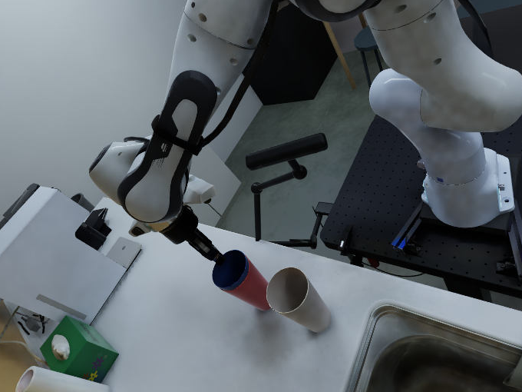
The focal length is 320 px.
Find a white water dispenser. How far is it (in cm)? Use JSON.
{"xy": [47, 275], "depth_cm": 101.4}
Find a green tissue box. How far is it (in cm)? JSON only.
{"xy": [71, 357], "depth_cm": 88.3}
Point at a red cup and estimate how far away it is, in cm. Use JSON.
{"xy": [259, 286], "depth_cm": 73.6}
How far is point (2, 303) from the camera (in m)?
1.45
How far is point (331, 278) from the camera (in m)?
0.76
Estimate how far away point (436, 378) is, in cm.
69.0
